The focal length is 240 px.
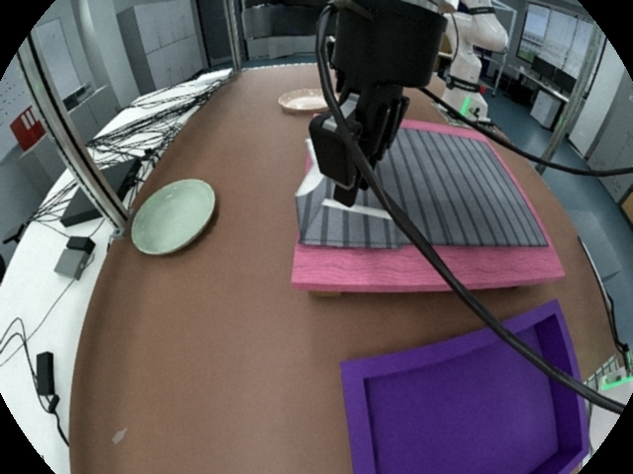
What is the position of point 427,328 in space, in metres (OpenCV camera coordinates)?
(0.161, 0.132, 0.309)

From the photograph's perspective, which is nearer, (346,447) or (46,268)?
(346,447)

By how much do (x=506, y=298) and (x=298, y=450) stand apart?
1.316ft

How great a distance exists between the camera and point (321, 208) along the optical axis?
32.1 centimetres

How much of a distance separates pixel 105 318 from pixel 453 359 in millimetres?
582

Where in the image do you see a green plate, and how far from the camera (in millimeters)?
(172, 217), 441 millimeters

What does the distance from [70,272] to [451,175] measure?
0.82 metres

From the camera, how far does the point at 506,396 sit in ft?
0.74

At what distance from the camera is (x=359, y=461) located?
0.17m

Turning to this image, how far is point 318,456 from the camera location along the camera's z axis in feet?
0.69

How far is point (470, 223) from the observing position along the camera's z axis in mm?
308

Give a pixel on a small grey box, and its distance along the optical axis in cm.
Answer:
[75, 265], 35.6 cm

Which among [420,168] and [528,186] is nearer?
[420,168]

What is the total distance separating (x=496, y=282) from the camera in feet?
0.85

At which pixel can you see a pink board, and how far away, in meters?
(308, 269), 0.278 meters

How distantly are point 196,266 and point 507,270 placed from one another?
0.49 meters

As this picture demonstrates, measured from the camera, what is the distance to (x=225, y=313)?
33.1cm

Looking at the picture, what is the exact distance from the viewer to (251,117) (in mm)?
705

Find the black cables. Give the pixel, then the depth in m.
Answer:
[149,151], 0.572 m

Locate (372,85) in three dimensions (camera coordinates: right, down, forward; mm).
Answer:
(35, -95, 130)
